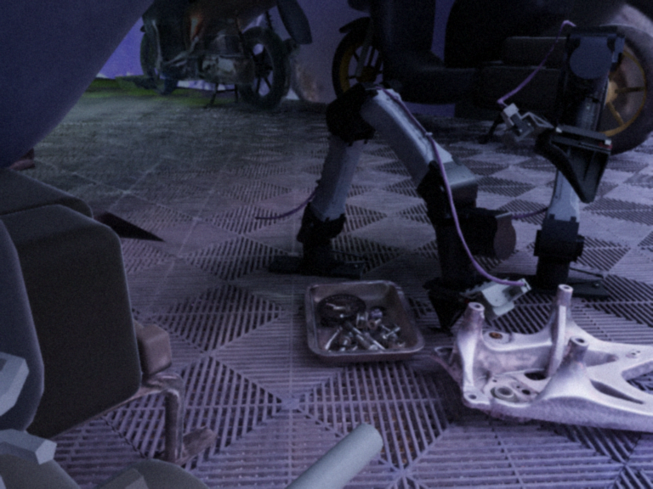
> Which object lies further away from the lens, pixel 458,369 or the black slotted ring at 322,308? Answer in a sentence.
Ranking pixel 458,369 and the black slotted ring at 322,308 by depth, the farther comes out as the black slotted ring at 322,308.
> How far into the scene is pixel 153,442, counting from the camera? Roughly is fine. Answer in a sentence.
The image puts pixel 153,442 at a depth of 72 cm.
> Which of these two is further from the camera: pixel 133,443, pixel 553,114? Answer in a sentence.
Comparing pixel 133,443 with pixel 553,114, the object at greater depth is pixel 553,114.
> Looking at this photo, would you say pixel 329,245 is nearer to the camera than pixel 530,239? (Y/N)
Y
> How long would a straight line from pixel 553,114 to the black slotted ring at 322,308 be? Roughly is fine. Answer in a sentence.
Measured in 3D, the distance from pixel 553,114 to the black slotted ring at 322,308 is 53 cm.
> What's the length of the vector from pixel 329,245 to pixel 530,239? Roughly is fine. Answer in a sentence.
In the real scene, pixel 329,245 and pixel 530,239 are separated by 56 cm, point to point.
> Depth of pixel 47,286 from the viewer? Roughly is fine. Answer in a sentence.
Pixel 47,286 lies at roughly 42 cm from the camera.
